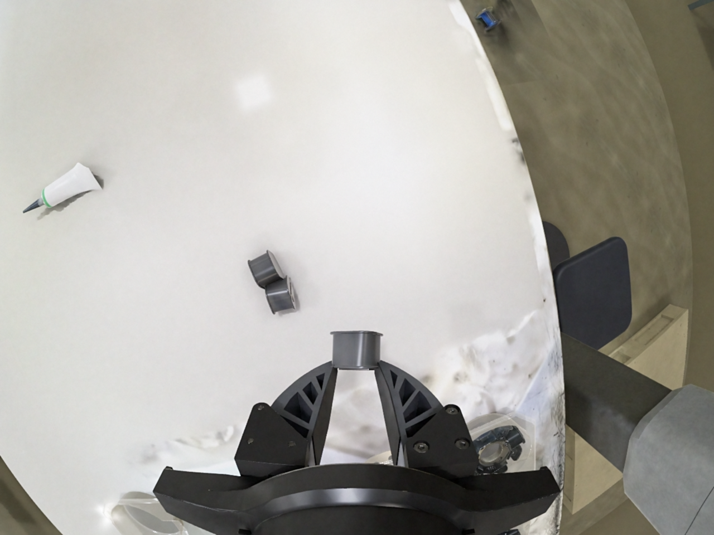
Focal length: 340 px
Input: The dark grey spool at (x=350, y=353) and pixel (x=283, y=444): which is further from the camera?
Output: dark grey spool at (x=350, y=353)
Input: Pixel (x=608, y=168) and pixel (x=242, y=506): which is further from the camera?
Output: pixel (x=608, y=168)
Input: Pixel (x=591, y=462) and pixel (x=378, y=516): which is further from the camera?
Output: pixel (x=591, y=462)
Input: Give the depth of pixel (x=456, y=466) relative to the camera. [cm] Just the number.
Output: 9.8
